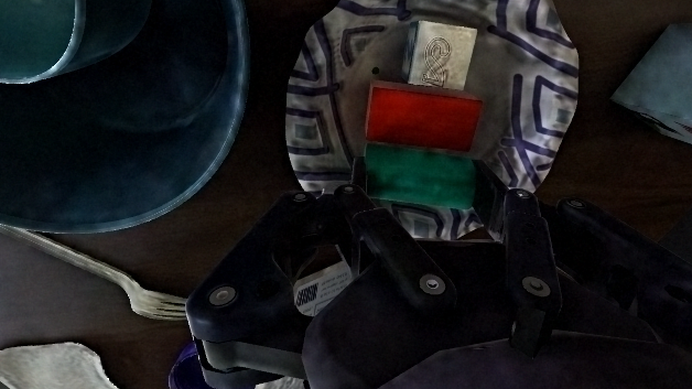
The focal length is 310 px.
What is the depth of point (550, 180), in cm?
21.8
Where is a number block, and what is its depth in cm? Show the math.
Pixel: (443, 63)
Edges: (404, 49), (470, 60)
Apparent span = sqrt((470 - 404)^2 + (60 - 49)^2) = 67 px
True span ≈ 3.6 cm
Distance = focal length * true span / apparent span = 310 * 3.6 / 67 = 16.7 cm
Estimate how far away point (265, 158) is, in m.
0.20
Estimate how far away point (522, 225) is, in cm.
9.6
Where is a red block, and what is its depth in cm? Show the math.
Pixel: (412, 111)
Edges: (367, 109), (476, 123)
Apparent span = sqrt((476 - 367)^2 + (123 - 109)^2) = 110 px
True span ≈ 6.0 cm
Distance = focal length * true span / apparent span = 310 * 6.0 / 110 = 16.9 cm
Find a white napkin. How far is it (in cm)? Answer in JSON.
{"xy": [55, 379], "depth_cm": 26.1}
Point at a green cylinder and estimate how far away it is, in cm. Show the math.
Pixel: (419, 185)
Edges: (415, 203), (422, 149)
Apparent span = sqrt((422 - 415)^2 + (203 - 149)^2) = 54 px
True span ≈ 2.9 cm
Distance = focal length * true span / apparent span = 310 * 2.9 / 54 = 16.6 cm
